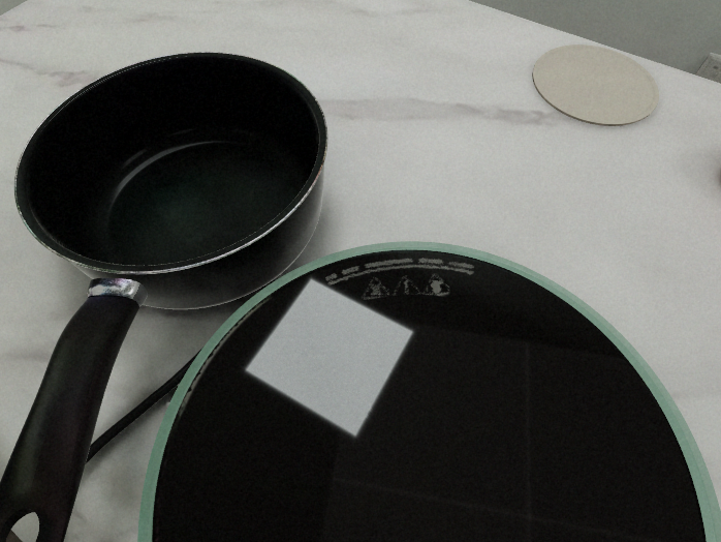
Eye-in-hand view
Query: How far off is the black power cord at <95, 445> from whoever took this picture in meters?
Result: 0.279 m
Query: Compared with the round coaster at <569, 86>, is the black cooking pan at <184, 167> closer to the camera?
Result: Yes
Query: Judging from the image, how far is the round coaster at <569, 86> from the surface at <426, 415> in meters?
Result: 0.389 m
